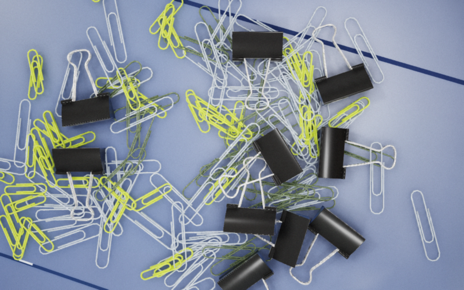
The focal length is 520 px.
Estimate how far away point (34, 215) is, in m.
0.352
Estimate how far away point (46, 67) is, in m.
0.350
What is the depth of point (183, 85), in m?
0.342
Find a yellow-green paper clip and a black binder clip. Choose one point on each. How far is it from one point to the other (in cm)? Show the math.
Yellow-green paper clip: pixel (19, 185), depth ≈ 35.0 cm
Black binder clip: pixel (290, 229), depth ≈ 32.7 cm
Gap in the image plane ≈ 18.3 cm
Depth gap = 35.0 − 32.7 = 2.3 cm
Total distance = √(gap in the image plane² + depth gap²) = √(18.3² + 2.3²) = 18.4 cm
